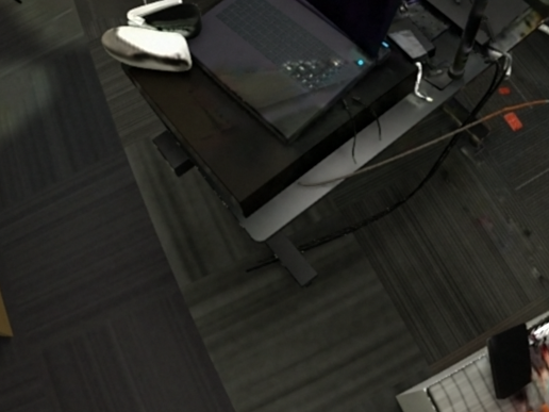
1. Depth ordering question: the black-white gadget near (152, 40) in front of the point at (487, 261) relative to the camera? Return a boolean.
true
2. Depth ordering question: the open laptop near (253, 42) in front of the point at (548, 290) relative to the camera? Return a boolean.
true
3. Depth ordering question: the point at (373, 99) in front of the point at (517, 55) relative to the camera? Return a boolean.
true
